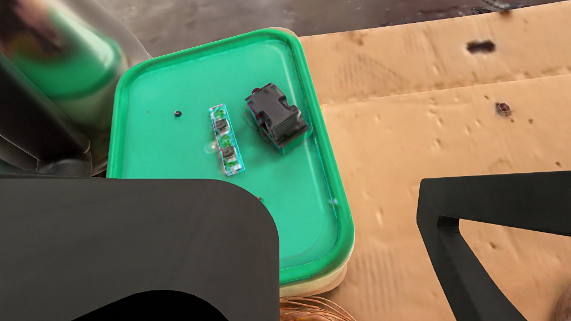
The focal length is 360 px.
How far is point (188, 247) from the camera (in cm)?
2.0
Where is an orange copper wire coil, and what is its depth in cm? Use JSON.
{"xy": [296, 315], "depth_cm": 22.3}
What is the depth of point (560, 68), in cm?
30.4
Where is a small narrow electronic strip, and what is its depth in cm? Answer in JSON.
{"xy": [228, 159], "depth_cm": 22.5}
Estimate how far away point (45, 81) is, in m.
0.26
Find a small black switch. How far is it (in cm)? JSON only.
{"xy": [264, 102], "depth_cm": 22.5}
